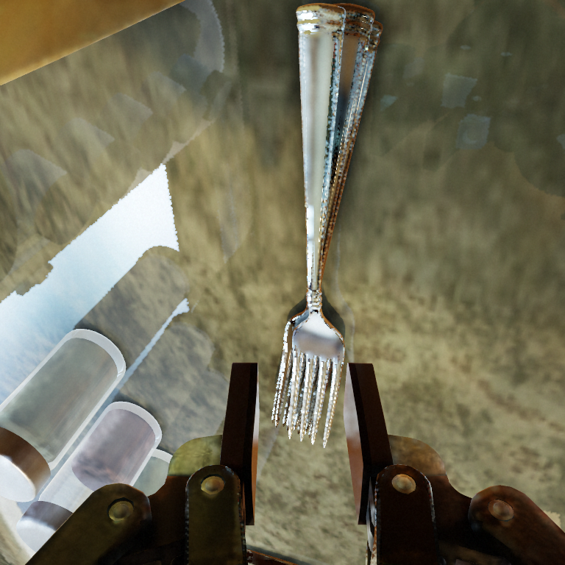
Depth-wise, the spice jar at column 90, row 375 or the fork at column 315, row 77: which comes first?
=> Checking the spice jar at column 90, row 375 against the fork at column 315, row 77, the one with less depth is the fork.
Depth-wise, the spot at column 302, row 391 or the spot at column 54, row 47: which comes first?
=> Checking the spot at column 302, row 391 against the spot at column 54, row 47, the one with less depth is the spot at column 54, row 47.
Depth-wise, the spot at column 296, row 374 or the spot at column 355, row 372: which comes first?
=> Checking the spot at column 296, row 374 against the spot at column 355, row 372, the one with less depth is the spot at column 355, row 372.
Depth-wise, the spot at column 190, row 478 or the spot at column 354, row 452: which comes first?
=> Checking the spot at column 190, row 478 against the spot at column 354, row 452, the one with less depth is the spot at column 190, row 478.
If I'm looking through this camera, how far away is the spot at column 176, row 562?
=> The estimated depth of the spot at column 176, row 562 from the camera is 11.8 cm.
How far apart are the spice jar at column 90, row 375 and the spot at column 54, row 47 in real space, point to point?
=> In the real scene, the spice jar at column 90, row 375 and the spot at column 54, row 47 are separated by 21.6 cm, point to point.
